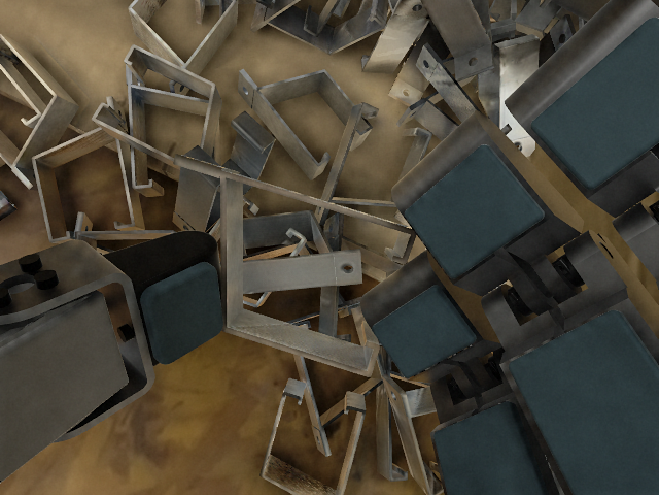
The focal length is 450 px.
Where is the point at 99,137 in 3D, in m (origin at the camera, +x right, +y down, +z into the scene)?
(-0.113, -0.054, 0.222)

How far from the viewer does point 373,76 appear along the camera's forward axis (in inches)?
10.66

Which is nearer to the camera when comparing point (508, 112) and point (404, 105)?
point (508, 112)

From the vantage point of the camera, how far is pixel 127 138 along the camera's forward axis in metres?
0.199

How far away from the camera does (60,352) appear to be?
0.285 ft

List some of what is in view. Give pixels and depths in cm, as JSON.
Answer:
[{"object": "bent metal strip", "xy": [140, 57], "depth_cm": 20.9}, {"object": "bent metal clip", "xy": [233, 196], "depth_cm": 12.1}]

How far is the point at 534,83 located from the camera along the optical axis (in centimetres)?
7.9

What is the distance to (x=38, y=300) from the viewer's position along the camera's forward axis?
0.270 ft

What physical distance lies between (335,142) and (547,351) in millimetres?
193

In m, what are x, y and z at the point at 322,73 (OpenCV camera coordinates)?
(-0.004, -0.093, 0.242)

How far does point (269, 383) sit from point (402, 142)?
15.4 cm

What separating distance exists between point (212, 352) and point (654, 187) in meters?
0.203

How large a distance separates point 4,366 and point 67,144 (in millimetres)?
165

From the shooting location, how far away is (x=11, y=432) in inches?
3.27

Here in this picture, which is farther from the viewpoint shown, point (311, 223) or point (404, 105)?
point (404, 105)

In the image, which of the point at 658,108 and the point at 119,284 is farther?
the point at 119,284

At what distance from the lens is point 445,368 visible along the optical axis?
11.7 centimetres

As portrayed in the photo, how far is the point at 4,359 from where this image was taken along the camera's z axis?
0.255 feet
